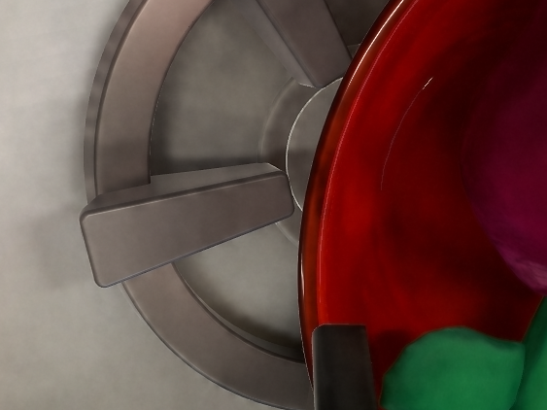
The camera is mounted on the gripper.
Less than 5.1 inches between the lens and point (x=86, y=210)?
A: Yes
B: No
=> B
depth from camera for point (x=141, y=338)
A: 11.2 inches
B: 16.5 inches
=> A
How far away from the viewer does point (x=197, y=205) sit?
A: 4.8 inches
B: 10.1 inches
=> B
